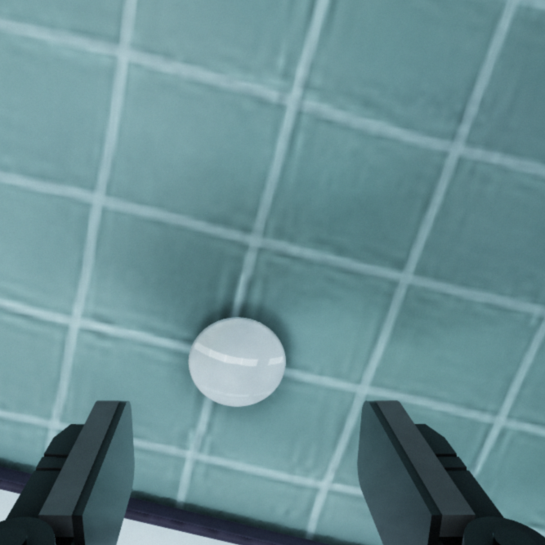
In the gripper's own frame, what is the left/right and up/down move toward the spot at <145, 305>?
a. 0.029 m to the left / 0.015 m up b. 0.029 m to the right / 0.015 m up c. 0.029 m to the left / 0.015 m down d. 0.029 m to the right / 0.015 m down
a
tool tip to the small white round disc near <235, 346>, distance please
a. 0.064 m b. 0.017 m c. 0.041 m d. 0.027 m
c
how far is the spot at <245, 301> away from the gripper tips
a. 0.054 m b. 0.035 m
a
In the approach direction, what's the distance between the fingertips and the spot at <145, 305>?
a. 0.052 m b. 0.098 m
a
